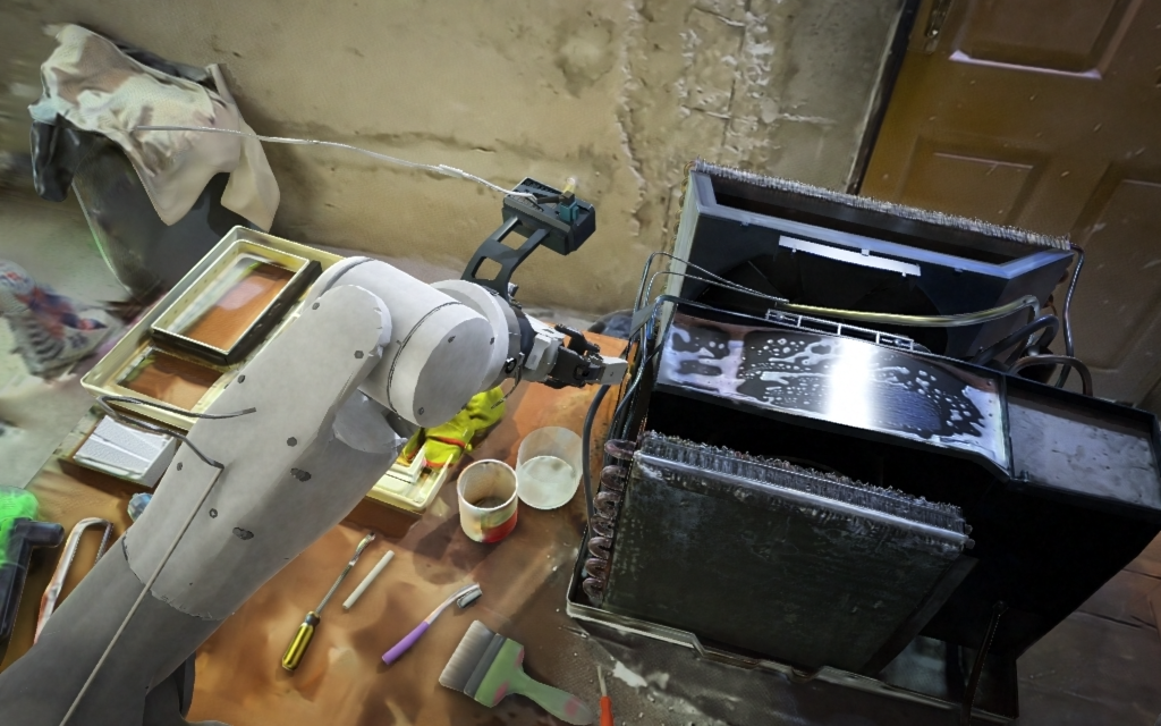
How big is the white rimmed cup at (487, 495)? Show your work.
Physical size ≈ 10.6 cm
Edge pixels: (487, 459), (487, 541)
Size in the image = 541 − 459 = 82 px
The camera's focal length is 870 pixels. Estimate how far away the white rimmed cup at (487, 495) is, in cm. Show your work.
Depth = focal length × physical size ÷ size in the image = 870 × 10.6 ÷ 82 = 112.5 cm
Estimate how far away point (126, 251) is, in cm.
220.6
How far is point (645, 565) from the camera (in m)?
0.947
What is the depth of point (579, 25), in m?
1.826
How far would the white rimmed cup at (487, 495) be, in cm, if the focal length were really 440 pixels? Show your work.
Depth = focal length × physical size ÷ size in the image = 440 × 10.6 ÷ 82 = 56.9 cm
